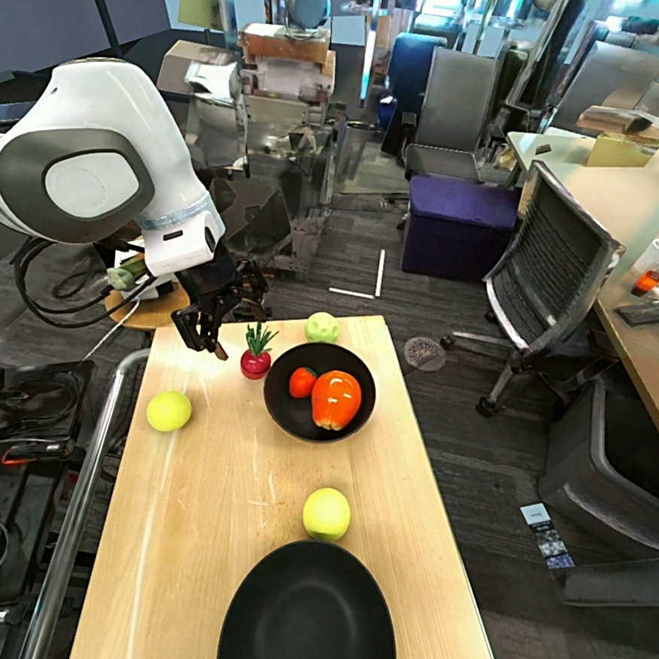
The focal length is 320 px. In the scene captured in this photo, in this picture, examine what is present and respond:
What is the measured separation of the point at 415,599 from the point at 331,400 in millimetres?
257

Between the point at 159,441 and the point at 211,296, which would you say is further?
the point at 159,441

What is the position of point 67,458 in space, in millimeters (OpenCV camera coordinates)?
(-477, 235, 587)

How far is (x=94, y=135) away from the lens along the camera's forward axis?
0.267m

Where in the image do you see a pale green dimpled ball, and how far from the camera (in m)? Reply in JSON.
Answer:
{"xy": [324, 327], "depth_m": 0.568}

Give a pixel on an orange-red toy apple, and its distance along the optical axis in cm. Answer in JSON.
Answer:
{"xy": [345, 400], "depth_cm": 46.8}

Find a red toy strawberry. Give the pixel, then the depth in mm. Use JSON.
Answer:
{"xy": [300, 383], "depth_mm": 513}

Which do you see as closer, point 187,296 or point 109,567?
point 109,567

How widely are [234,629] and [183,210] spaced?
44.0 centimetres

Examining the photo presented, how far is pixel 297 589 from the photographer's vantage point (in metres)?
0.383

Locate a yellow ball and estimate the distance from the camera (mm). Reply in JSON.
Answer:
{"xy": [324, 517], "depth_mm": 384}

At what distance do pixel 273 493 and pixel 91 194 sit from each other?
406mm

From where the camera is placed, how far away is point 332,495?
404mm

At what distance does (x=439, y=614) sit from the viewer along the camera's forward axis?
38.0cm

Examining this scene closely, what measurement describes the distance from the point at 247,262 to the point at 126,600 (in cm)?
43.6

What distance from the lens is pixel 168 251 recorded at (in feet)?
1.066

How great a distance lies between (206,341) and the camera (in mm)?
442

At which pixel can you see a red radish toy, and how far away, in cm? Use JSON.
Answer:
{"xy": [260, 362], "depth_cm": 52.2}

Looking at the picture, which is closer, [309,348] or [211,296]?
[211,296]

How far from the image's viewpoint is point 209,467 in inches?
18.29

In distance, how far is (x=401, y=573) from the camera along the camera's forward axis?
402 mm

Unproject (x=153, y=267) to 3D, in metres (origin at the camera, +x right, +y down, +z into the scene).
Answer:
(-0.177, -0.062, 0.325)
